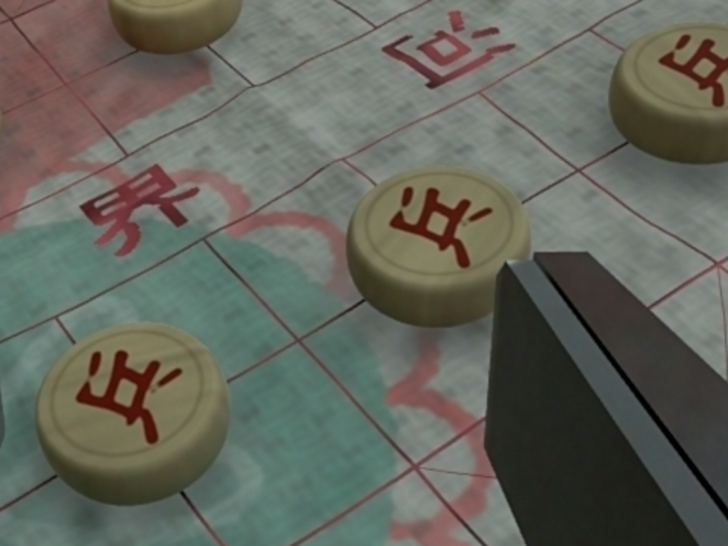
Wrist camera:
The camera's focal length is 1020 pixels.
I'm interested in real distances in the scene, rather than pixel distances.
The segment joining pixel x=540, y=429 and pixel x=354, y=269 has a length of 0.094m.
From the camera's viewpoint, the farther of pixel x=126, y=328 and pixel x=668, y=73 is pixel x=668, y=73.
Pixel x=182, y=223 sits 0.181m from the camera.
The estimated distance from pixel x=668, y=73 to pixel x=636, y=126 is 0.010m.
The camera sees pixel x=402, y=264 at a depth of 0.156m.
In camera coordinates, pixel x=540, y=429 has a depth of 0.068m.
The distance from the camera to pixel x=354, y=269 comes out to 0.160m.
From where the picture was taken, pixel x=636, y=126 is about 0.181m away.
